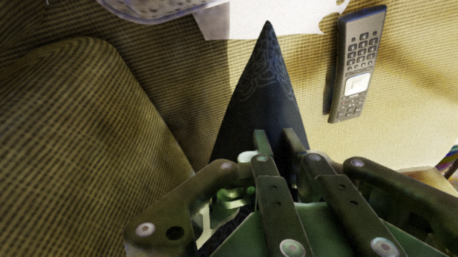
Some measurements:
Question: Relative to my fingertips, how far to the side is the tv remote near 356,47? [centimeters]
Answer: Just about 13.1 cm right.

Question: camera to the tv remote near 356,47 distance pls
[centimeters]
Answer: It's roughly 31.6 cm from the lens.

